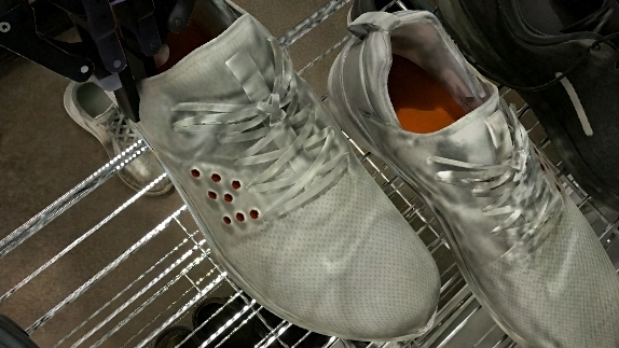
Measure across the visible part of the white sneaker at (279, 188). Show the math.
True size ≈ 11.4 cm
Endpoints: (204, 240), (347, 141)
Apparent size = √((347 - 204)² + (240 - 141)²) = 174 px
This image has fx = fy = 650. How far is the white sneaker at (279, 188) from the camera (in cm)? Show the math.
Depth = focal length × true size / apparent size = 650 × 11.4 / 174 = 42.6 cm
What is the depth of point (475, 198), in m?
0.440
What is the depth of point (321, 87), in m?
1.499
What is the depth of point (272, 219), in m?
0.387
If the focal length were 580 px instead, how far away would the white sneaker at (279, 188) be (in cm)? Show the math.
Depth = focal length × true size / apparent size = 580 × 11.4 / 174 = 38.0 cm
